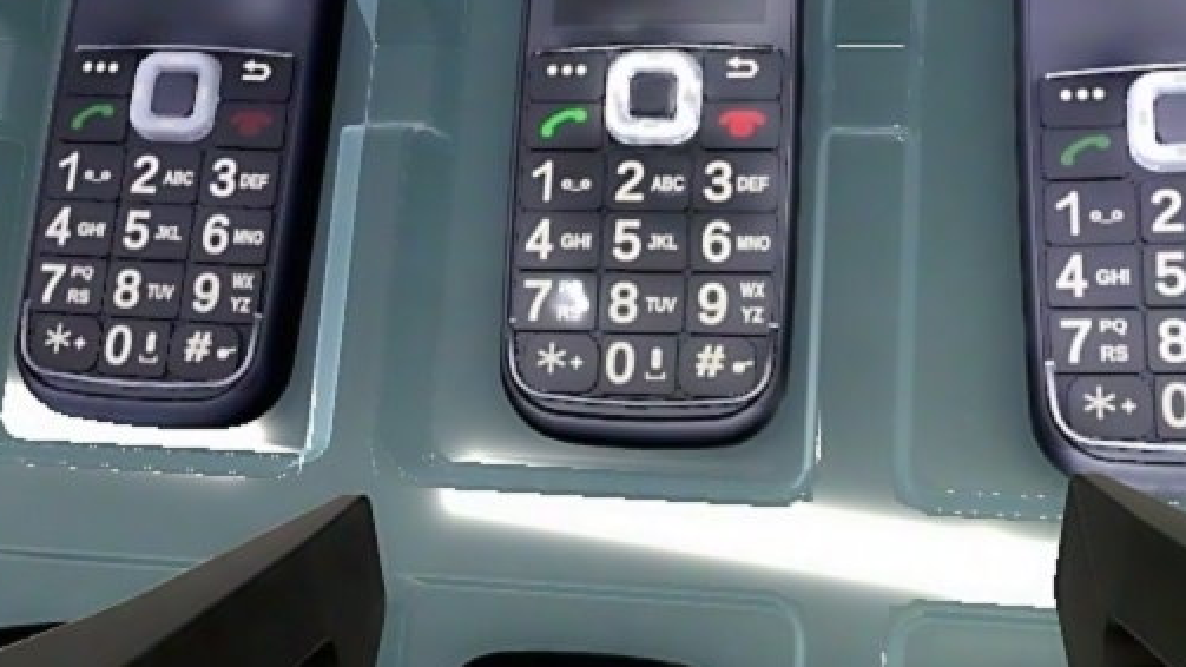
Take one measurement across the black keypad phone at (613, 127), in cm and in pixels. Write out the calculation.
Actual span ≈ 5.4 cm
Edge pixels: (511, 122), (803, 137)
Span in the image = √((803 - 511)² + (137 - 122)²) = 292 px
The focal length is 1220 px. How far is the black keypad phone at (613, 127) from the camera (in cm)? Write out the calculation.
Distance = focal length × actual span / span in the image = 1220 × 5.4 / 292 = 22.6 cm
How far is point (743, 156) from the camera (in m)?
0.22
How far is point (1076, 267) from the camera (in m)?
0.21
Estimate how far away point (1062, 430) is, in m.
0.20
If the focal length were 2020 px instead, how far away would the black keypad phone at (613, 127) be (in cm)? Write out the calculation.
Distance = focal length × actual span / span in the image = 2020 × 5.4 / 292 = 37.4 cm
